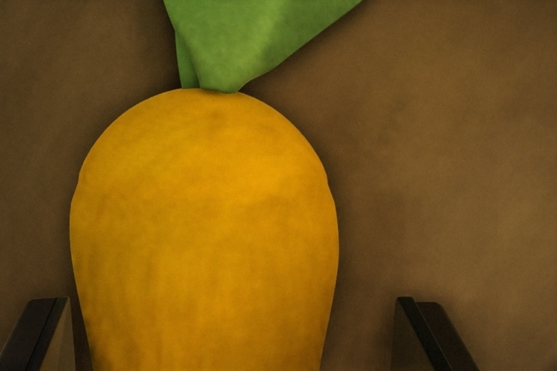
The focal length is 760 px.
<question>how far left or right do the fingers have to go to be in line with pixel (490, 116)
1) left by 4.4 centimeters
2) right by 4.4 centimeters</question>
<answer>2</answer>
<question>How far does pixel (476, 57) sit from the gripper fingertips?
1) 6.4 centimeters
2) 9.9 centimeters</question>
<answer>1</answer>
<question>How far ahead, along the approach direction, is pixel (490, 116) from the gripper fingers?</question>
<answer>1.1 centimeters</answer>
